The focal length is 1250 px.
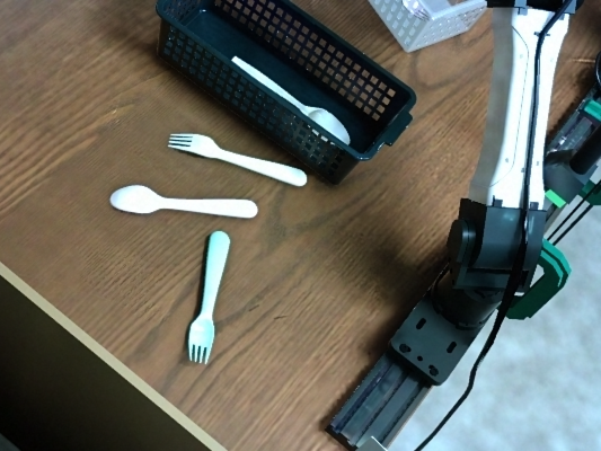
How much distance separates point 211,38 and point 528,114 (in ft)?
1.387

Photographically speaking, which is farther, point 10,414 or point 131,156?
point 131,156

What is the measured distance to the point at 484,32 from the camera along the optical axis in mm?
1612

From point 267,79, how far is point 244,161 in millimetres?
121

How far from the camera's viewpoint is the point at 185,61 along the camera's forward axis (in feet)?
4.618

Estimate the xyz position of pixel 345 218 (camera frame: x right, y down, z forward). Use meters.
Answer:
(0.051, -0.008, 1.406)

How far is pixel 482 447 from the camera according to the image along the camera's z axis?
2164mm

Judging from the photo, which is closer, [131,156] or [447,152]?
[131,156]

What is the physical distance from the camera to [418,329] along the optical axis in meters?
1.312

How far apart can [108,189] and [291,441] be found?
0.331 meters

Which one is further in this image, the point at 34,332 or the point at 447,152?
the point at 447,152

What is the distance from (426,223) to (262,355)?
0.271m

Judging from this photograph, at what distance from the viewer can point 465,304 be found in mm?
1294

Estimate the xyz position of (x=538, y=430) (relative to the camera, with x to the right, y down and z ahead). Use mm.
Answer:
(419, 361, 2214)

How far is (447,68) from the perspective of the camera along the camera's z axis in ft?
5.128

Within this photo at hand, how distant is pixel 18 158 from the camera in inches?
52.03

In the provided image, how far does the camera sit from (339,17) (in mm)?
1553
